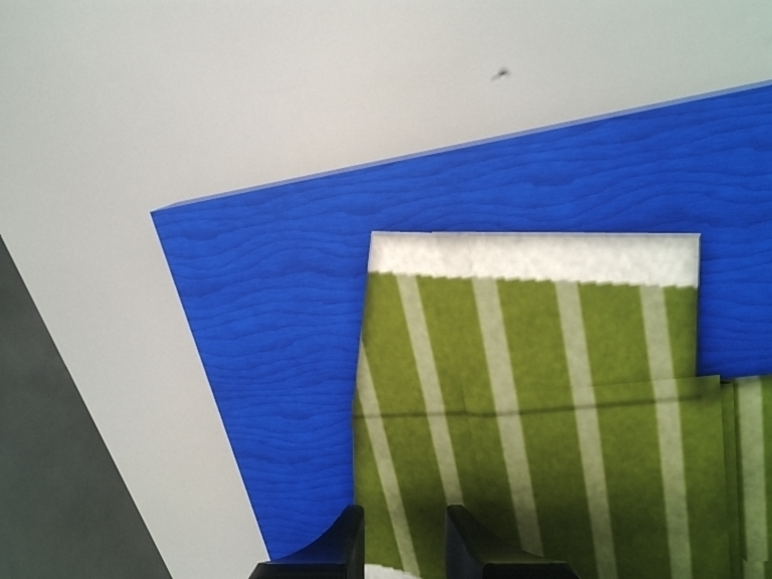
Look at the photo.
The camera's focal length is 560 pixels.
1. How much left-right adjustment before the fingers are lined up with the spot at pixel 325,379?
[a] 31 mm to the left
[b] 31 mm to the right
a
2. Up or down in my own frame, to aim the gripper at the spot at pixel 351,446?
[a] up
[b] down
a
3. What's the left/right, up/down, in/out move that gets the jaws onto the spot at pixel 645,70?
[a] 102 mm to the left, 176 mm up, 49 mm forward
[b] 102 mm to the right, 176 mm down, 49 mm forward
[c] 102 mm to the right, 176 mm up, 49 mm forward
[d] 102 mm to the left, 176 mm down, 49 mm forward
c
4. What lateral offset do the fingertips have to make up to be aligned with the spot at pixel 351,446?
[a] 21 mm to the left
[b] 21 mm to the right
a
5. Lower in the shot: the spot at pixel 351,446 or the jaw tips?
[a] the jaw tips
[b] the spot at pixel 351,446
a
